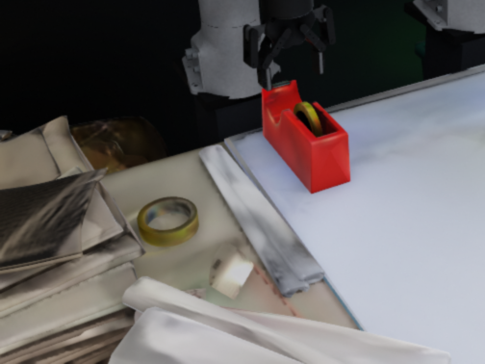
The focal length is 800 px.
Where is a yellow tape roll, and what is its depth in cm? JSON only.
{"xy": [164, 202], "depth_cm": 123.0}
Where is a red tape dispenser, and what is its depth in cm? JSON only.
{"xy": [311, 152], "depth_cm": 121.5}
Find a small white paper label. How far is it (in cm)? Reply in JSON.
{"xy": [227, 269], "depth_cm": 111.0}
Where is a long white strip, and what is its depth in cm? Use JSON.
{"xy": [247, 205], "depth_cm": 122.4}
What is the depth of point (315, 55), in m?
1.208
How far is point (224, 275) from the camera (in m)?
1.097
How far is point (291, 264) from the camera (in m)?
1.109
